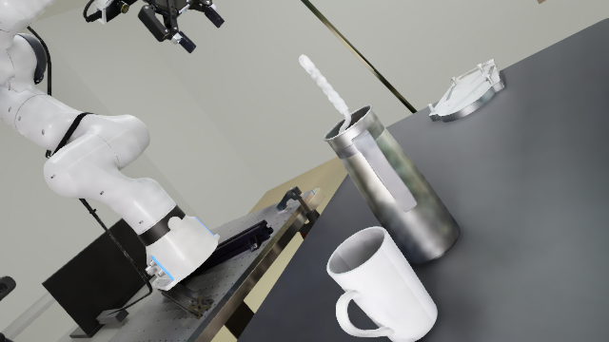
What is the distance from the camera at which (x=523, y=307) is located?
0.472 metres

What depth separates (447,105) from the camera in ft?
3.687

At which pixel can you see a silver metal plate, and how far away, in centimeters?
(466, 103), 105.2 centimeters

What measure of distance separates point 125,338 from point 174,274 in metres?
0.276

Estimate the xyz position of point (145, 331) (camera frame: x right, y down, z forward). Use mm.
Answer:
(-386, 389, 1083)

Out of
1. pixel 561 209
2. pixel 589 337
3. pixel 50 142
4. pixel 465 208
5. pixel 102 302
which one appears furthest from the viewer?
pixel 102 302

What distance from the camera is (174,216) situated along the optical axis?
40.48 inches

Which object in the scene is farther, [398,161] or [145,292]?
[145,292]

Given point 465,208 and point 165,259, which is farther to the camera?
point 165,259

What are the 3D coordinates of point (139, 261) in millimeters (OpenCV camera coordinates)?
(-583, 321, 1578)

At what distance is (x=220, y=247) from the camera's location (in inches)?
44.46

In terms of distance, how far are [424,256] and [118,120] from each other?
755mm

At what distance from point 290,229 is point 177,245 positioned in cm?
26.8

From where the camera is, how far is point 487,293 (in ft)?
1.714

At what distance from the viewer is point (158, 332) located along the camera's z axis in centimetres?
101.3

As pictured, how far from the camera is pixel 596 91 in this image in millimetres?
755

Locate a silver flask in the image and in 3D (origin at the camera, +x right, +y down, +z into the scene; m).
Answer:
(410, 227), at (0.149, 0.079, 0.627)

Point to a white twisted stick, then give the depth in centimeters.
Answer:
(330,90), 64.9 centimeters

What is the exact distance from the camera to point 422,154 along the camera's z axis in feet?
3.321

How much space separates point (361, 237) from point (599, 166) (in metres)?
0.327

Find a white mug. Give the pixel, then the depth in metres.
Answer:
(361, 276), 0.500 metres
